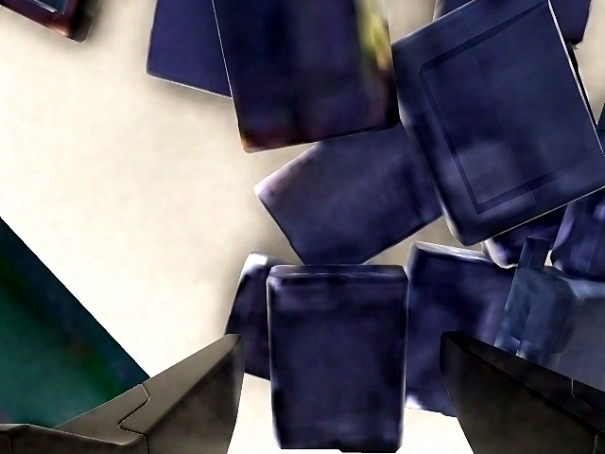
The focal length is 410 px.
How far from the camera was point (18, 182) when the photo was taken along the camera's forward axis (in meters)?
0.122

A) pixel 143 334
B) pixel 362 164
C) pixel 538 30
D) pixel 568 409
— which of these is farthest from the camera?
pixel 143 334

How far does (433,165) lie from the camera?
0.287 feet

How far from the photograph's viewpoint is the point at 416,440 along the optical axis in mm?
135

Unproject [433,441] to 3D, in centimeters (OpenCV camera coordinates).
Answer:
(4.3, 7.0, 13.4)

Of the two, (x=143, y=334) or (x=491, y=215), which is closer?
(x=491, y=215)

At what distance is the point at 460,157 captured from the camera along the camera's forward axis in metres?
0.088

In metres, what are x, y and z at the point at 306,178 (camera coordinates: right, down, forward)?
(0.001, -0.012, 0.104)

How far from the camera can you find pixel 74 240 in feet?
0.412

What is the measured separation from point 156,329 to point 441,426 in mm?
97

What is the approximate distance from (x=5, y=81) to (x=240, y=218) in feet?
0.250

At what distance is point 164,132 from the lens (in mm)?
117

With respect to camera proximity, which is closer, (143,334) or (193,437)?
(193,437)

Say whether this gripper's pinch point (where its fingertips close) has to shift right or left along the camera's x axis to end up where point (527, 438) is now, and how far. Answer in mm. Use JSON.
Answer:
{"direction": "right", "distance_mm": 28}

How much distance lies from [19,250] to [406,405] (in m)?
0.127

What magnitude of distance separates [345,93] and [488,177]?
38mm

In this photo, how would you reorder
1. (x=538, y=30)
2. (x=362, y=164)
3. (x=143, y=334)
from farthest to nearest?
(x=143, y=334) → (x=362, y=164) → (x=538, y=30)

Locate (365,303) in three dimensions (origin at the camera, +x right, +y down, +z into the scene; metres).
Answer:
(0.014, 0.018, 0.095)

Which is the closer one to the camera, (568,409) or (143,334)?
(568,409)

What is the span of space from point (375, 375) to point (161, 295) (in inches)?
2.74

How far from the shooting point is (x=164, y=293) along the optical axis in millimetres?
128

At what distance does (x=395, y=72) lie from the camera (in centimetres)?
8.3

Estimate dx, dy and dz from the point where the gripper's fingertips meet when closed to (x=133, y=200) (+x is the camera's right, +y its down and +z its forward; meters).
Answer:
(-0.060, -0.041, 0.014)

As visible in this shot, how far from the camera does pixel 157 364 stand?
13.3 cm

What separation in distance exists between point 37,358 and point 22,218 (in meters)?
0.049

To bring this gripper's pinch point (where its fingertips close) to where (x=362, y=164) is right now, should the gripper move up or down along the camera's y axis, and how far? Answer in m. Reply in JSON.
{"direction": "up", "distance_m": 0.049}

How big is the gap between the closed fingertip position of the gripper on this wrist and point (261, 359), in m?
0.024
